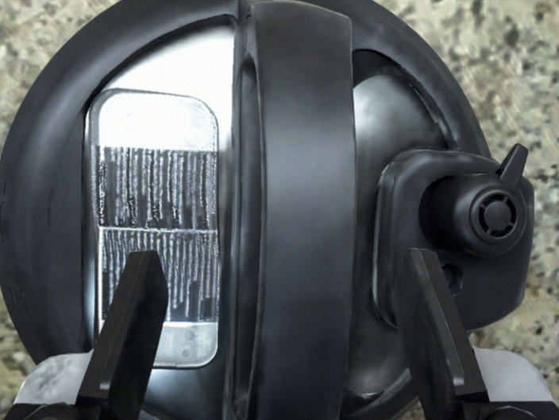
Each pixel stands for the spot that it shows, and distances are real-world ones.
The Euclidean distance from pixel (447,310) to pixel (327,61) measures 7.8 cm.
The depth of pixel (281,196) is 11.1 cm.
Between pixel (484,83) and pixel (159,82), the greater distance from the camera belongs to pixel (484,83).
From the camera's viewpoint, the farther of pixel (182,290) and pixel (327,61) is pixel (182,290).
